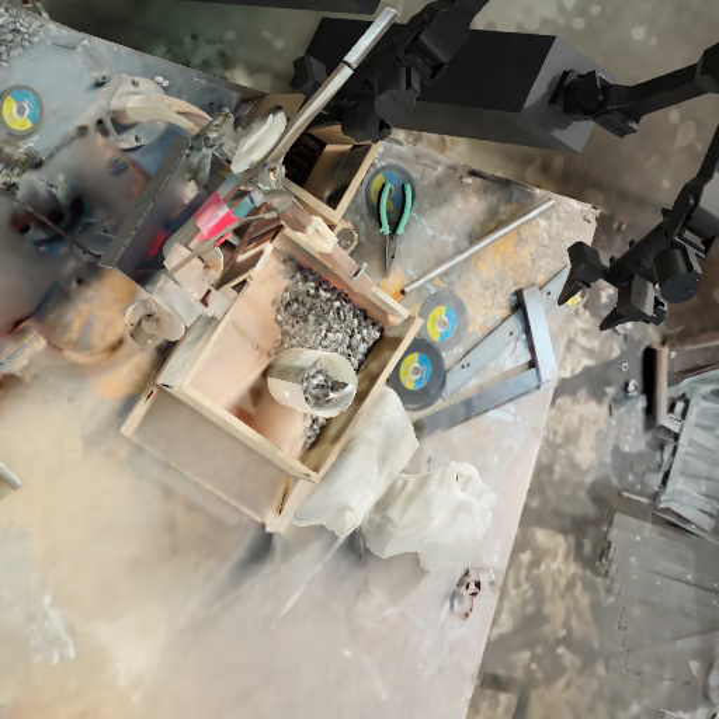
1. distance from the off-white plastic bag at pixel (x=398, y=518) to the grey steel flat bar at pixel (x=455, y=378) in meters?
Approximately 0.26 m.
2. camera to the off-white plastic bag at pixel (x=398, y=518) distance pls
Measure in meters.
Maybe 4.49 m.
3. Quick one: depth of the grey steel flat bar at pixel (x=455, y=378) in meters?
The depth is 4.60 m.
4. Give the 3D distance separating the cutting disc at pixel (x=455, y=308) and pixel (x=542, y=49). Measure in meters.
~0.44 m
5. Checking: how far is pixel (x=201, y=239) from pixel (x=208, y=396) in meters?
Around 0.42 m.
